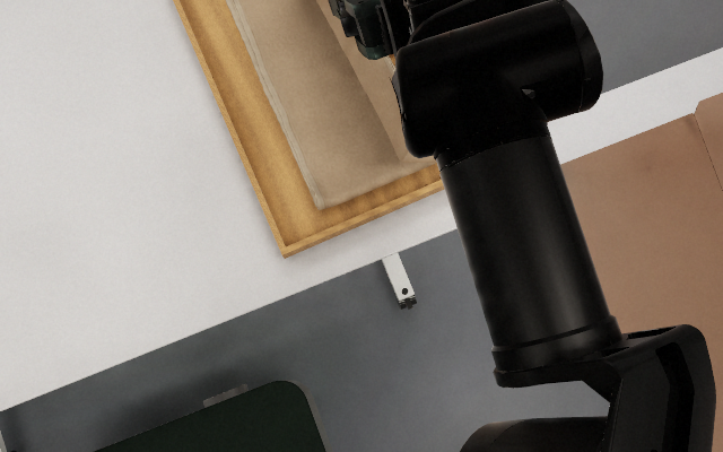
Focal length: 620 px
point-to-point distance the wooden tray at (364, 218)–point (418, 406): 85.6 centimetres
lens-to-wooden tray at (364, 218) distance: 79.1 centimetres
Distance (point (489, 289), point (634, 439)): 11.6 centimetres
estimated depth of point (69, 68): 86.2 centimetres
